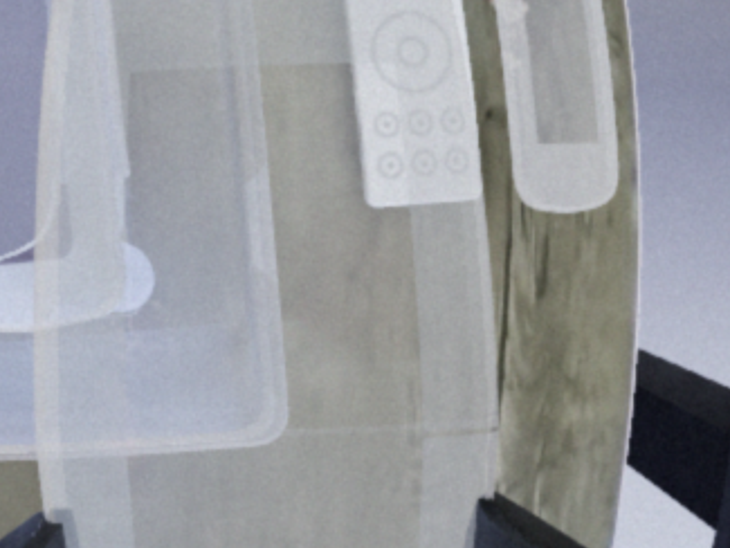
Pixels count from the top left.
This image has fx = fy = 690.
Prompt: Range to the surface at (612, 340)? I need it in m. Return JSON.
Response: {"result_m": 0.276}

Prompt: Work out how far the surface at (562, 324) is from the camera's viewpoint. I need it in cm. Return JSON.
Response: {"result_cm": 27.0}

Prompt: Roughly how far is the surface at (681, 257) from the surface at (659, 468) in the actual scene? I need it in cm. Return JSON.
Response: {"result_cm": 82.6}

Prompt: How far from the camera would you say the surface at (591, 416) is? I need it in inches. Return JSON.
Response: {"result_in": 11.0}

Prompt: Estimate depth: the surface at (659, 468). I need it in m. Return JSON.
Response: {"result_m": 0.393}

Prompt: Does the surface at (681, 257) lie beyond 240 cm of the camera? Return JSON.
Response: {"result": false}

